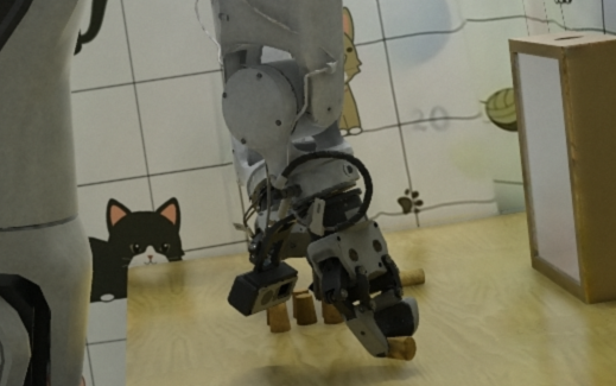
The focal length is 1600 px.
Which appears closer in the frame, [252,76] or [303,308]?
[252,76]

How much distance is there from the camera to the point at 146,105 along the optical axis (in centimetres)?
217.0

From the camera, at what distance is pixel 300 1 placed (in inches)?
55.46

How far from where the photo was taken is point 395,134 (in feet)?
7.215

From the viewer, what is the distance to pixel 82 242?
1637 mm

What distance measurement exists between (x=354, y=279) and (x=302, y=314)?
10.66 inches

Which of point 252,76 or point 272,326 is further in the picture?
point 272,326

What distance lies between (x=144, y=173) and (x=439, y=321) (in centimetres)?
65.8

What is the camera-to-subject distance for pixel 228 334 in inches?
67.65

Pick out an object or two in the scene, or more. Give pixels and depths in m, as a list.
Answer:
- tall brown box (610, 260): 1.641 m

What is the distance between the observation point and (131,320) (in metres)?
1.854

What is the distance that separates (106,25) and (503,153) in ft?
1.899

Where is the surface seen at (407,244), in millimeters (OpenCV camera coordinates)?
(132, 68, 2112)

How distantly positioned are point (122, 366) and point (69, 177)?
648mm

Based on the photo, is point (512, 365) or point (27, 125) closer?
point (512, 365)

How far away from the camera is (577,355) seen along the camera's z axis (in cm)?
145.4

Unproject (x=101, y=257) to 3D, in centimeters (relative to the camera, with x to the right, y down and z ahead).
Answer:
(-28.3, 8.8, 219.8)

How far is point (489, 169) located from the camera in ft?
7.346
